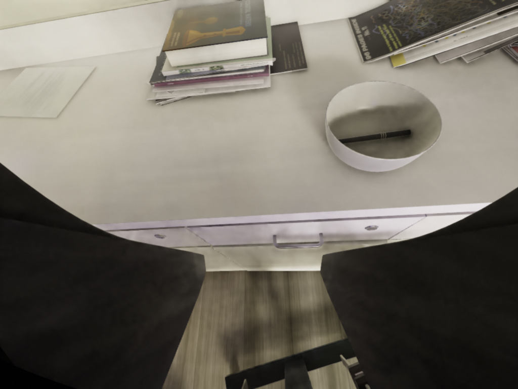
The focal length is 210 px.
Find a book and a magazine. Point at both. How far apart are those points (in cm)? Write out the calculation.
Book: pixel (221, 25), depth ≈ 48.4 cm
Magazine: pixel (224, 83), depth ≈ 48.1 cm
Difference across the image ≈ 13.7 cm
Depth difference = 48.4 - 48.1 = 0.3 cm
Total distance = √(difference across the image² + depth difference²) = √(13.7² + 0.3²) = 13.7 cm
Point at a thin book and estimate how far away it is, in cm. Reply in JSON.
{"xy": [183, 70], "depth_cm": 48.5}
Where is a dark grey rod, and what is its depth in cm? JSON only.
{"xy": [364, 139], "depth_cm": 36.4}
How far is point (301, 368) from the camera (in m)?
0.728
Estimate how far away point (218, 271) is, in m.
1.151
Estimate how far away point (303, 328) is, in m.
0.985
